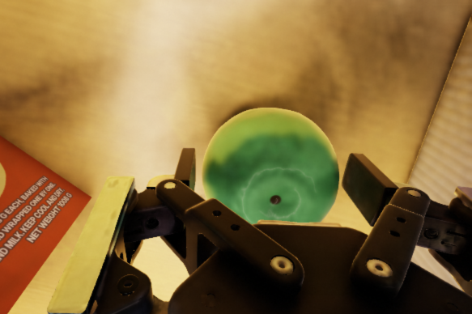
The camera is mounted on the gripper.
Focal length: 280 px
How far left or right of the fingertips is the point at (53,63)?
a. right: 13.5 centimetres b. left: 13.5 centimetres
b

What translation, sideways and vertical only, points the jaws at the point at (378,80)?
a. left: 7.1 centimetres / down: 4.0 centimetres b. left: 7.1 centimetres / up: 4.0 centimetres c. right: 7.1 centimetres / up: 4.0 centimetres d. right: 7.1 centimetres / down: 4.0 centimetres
c

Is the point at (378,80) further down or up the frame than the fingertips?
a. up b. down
a

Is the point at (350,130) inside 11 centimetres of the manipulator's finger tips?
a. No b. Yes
b

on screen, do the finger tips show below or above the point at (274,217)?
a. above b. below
a

